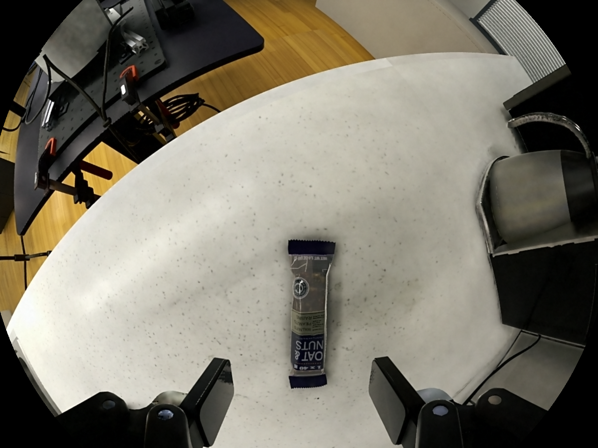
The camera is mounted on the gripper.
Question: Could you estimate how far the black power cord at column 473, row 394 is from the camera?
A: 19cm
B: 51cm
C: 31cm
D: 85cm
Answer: A: 19cm

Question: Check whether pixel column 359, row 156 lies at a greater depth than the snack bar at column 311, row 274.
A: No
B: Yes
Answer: B: Yes

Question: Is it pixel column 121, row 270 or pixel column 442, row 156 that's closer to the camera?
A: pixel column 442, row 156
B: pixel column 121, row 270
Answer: B: pixel column 121, row 270

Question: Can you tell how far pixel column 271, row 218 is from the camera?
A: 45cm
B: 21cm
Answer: B: 21cm

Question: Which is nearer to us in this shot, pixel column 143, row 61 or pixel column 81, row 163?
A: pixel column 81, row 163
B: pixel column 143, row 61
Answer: B: pixel column 143, row 61

